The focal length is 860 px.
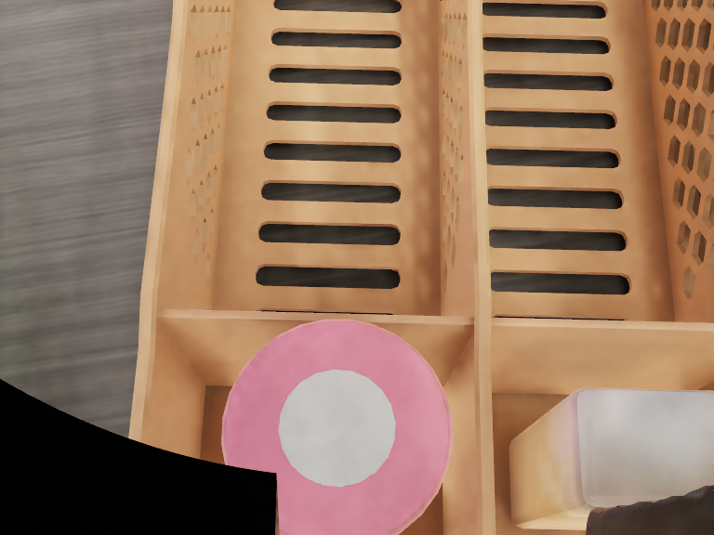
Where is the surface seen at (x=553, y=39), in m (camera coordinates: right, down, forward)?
(0.077, -0.090, 0.339)

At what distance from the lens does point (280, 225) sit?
1.021ft

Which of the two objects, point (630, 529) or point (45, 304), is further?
point (45, 304)

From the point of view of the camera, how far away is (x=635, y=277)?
11.72 inches

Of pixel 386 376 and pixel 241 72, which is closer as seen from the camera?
pixel 386 376

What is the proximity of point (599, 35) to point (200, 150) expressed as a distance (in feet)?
0.541

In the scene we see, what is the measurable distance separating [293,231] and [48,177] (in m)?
0.093

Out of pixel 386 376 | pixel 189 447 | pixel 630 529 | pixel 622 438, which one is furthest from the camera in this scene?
pixel 189 447

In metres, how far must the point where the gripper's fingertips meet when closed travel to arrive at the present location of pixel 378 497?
0.043

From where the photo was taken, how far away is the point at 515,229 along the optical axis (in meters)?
0.305

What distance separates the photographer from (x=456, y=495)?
23.8 centimetres

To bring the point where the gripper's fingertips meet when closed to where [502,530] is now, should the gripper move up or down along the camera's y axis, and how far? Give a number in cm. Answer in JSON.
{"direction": "down", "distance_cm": 5.3}

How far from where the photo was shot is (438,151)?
1.026 feet

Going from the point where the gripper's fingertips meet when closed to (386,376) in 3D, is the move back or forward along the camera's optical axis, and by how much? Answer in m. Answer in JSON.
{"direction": "forward", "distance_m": 0.048}

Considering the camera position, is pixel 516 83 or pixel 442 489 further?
pixel 516 83

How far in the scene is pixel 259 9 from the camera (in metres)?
0.332

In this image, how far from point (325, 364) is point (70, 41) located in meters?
0.227

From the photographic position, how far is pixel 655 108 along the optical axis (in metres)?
0.317

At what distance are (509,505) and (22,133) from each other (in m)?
0.220

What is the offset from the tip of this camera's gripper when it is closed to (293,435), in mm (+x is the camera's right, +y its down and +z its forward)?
(-10, 2, 44)

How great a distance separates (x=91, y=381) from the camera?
29.1 cm

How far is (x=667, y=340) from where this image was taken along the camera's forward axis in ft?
0.710

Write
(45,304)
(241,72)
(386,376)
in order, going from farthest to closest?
(241,72)
(45,304)
(386,376)

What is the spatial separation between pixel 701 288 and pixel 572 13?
0.131 metres

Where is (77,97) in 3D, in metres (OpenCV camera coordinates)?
(-0.106, -0.064, 0.327)

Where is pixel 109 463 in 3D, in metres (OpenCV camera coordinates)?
(-0.005, 0.004, 0.017)

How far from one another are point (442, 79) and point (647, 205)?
0.281 ft
